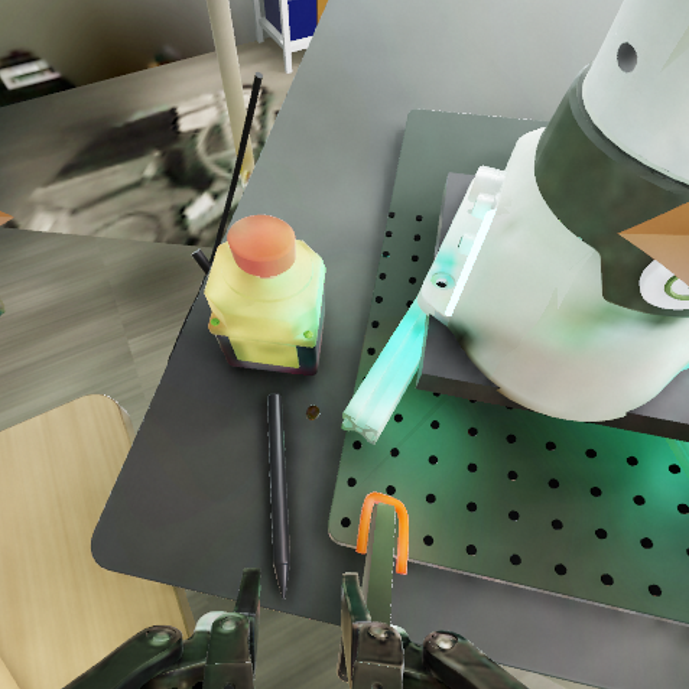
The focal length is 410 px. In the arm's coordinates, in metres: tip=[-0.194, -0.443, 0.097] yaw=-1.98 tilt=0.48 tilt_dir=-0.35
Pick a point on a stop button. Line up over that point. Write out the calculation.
Stop button: pixel (266, 328)
Spot straight below the gripper: (311, 600)
Error right in the picture ≈ -0.028 m
Error up in the picture ≈ 0.156 m
Picture right, in the arm's axes = (cos(yaw), sin(yaw)) = (cos(-1.98), sin(-1.98)) = (-0.398, -0.917)
Picture up, in the arm's axes = (-sin(yaw), cos(yaw)) = (0.917, -0.398)
Move = error right × picture right + error up × picture up = -0.028 × (-0.398, -0.917) + 0.156 × (0.917, -0.398) = (0.154, -0.036) m
New position = tip + move = (-0.194, -0.443) + (0.154, -0.036) = (-0.040, -0.479) m
Length of the move = √(0.154² + (-0.036)²) = 0.158 m
Lined up to begin with (within 0.02 m)? 0.158 ≥ 0.02, so no
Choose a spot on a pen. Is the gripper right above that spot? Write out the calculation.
Pen: pixel (275, 413)
Spot straight below the gripper: (311, 600)
Error right in the picture ≈ -0.027 m
Error up in the picture ≈ 0.117 m
Picture right, in the arm's axes = (cos(yaw), sin(yaw)) = (cos(-1.98), sin(-1.98)) = (-0.398, -0.917)
Picture up, in the arm's axes = (-sin(yaw), cos(yaw)) = (0.917, -0.398)
Move = error right × picture right + error up × picture up = -0.027 × (-0.398, -0.917) + 0.117 × (0.917, -0.398) = (0.118, -0.022) m
New position = tip + move = (-0.194, -0.443) + (0.118, -0.022) = (-0.076, -0.465) m
Length of the move = √(0.118² + (-0.022)²) = 0.120 m
Lined up (within 0.02 m)? 0.120 ≥ 0.02, so no
